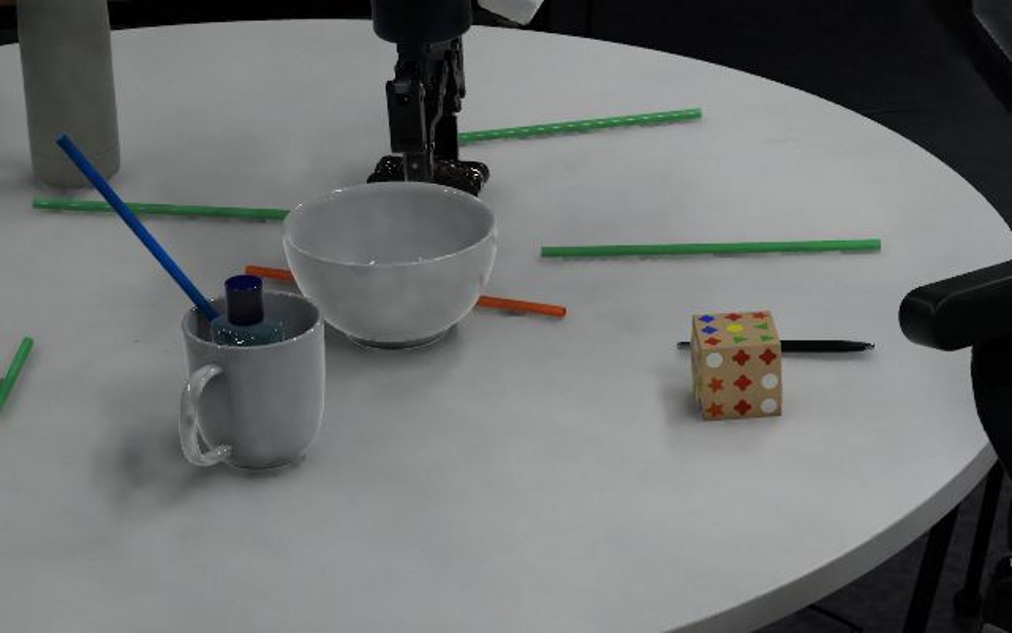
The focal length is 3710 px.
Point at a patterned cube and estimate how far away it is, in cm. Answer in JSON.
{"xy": [739, 377], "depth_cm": 245.8}
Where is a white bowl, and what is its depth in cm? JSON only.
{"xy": [367, 252], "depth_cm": 266.5}
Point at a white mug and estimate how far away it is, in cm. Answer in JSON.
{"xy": [274, 383], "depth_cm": 238.7}
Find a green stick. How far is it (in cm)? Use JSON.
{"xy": [622, 121], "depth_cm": 296.1}
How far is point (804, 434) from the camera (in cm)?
244.8
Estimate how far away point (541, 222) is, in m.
2.793
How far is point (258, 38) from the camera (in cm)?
318.7
